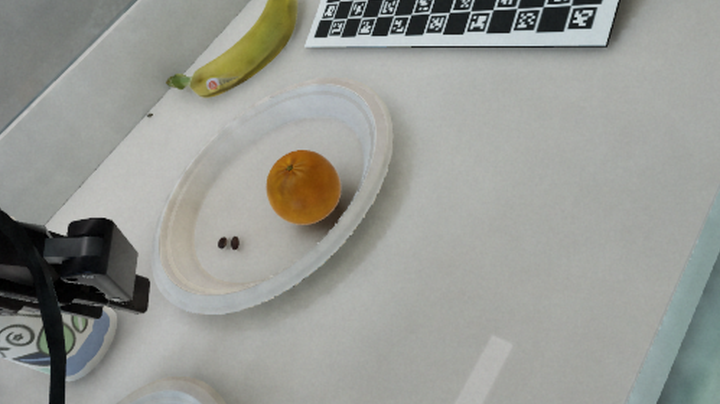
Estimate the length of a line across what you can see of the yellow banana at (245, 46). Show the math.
Physical size ~ 15.4 cm
Opposite edges: (193, 92), (297, 3)
Size in pixels = sqrt((297 - 193)**2 + (92 - 3)**2) = 137 px
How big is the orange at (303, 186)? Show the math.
Physical size ~ 5.0 cm
Opposite edges: (277, 213), (328, 161)
Size in pixels = sqrt((328 - 277)**2 + (213 - 161)**2) = 73 px
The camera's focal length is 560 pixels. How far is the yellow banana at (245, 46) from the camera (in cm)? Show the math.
Distance = focal length * physical size / size in pixels = 560 * 15.4 / 137 = 62.9 cm
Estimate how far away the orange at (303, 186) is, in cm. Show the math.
Distance = focal length * physical size / size in pixels = 560 * 5.0 / 73 = 38.4 cm
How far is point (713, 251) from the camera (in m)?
0.28
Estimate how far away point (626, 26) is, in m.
0.37
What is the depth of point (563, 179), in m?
0.32
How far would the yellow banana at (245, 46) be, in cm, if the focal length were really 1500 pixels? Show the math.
Distance = focal length * physical size / size in pixels = 1500 * 15.4 / 137 = 168.6 cm
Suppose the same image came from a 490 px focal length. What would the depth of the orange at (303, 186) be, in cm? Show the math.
Distance = focal length * physical size / size in pixels = 490 * 5.0 / 73 = 33.6 cm
